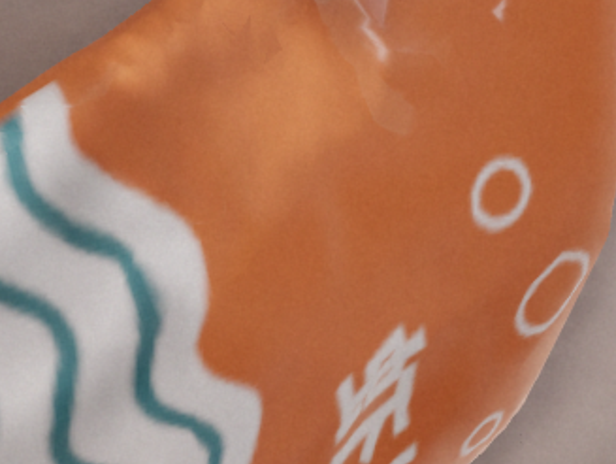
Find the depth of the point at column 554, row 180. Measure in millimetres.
~123 millimetres
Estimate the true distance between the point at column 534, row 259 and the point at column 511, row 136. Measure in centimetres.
~1.4 centimetres
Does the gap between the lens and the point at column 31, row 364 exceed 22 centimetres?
No
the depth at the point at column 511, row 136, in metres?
~0.118 metres
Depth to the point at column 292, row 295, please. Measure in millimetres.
~103 millimetres
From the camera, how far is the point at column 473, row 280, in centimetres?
~12.2 centimetres
